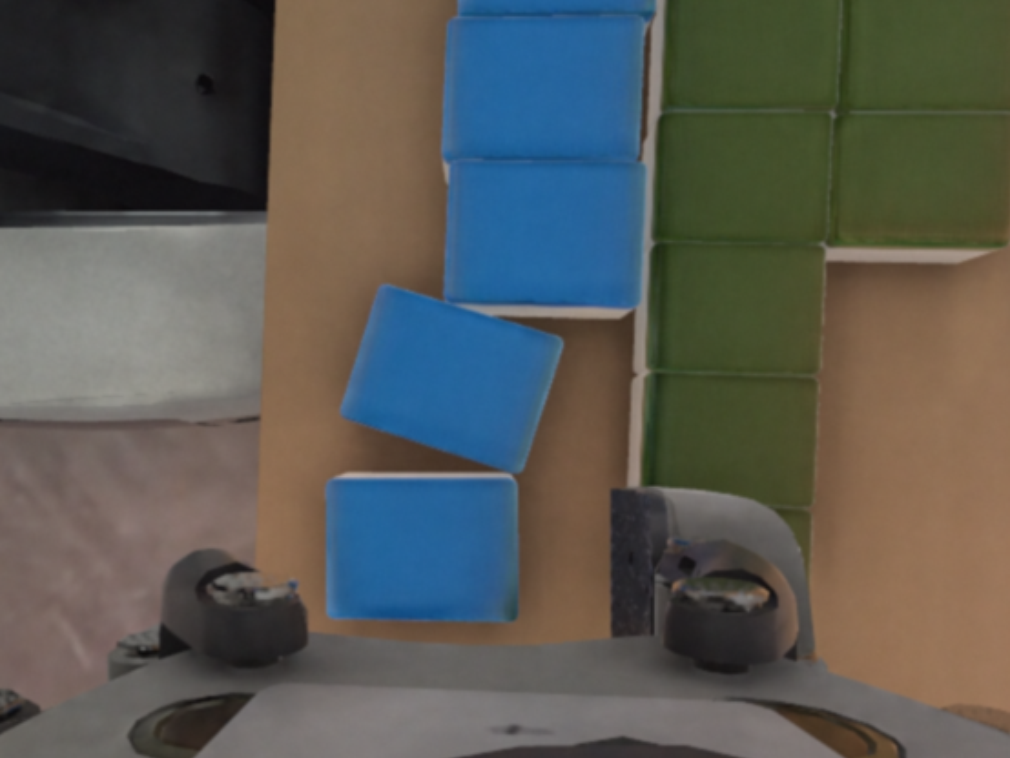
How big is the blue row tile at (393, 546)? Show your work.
Actual size ≈ 4.2 cm
Opposite edges: (326, 546), (517, 548)
Size in pixels = sqrt((517 - 326)^2 + (548 - 546)^2) = 191 px
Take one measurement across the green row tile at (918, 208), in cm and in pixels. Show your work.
Actual size ≈ 3.2 cm
Opposite edges: (918, 113), (918, 262)
Size in pixels = 262 - 113 = 149 px
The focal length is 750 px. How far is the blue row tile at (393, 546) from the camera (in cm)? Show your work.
Distance = focal length * actual size / size in pixels = 750 * 4.2 / 191 = 16.5 cm
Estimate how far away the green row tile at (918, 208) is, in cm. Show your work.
Distance = focal length * actual size / size in pixels = 750 * 3.2 / 149 = 16.1 cm
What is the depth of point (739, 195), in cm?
16.1
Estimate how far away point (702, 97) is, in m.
0.162
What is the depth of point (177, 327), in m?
0.586
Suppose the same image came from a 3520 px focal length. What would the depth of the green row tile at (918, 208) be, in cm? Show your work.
Distance = focal length * actual size / size in pixels = 3520 * 3.2 / 149 = 75.6 cm
